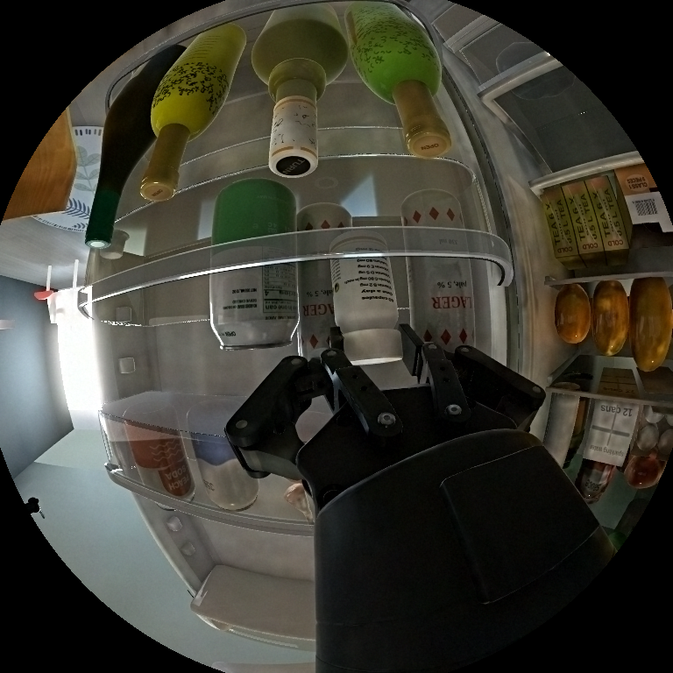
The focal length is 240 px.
How far forward is the yellow bottle @ (188, 110), measured from the fingertips along where the gripper points in m? Number only.

0.015

Sideways adjustment for the pale green bottle @ (280, 67) in m? Number only. Use signs: + is left.

+0.061

What distance is the green printed box @ (583, 229) from the robot's fingertips in m? Number only.

0.444

